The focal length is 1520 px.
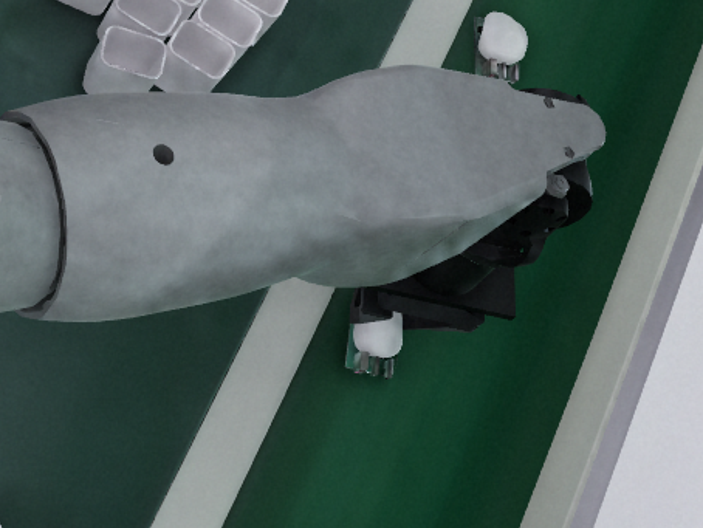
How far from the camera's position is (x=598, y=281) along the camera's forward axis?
1.144 meters

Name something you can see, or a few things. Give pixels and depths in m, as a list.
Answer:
- circuit board (373, 358): 1.029 m

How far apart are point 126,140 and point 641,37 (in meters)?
0.664

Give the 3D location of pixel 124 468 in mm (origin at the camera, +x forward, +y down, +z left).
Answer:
(959, 130, 144)

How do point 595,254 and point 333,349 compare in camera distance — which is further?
point 595,254

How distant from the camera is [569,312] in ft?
3.696

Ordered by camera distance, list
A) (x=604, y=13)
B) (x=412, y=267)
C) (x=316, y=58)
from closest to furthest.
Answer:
(x=412, y=267), (x=316, y=58), (x=604, y=13)

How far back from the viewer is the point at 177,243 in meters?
0.669

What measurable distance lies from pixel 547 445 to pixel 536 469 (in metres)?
0.021

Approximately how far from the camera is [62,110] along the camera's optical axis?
0.665 meters

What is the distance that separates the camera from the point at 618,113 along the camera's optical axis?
1.193m

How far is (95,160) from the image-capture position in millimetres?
649

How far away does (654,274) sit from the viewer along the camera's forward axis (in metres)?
0.631

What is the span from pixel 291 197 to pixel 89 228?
10.6 centimetres

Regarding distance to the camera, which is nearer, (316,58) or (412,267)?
(412,267)

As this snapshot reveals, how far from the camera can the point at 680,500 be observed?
22.83 inches

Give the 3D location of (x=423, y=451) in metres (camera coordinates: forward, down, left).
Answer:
(1.050, 0.129, -0.049)

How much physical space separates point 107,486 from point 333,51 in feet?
1.181
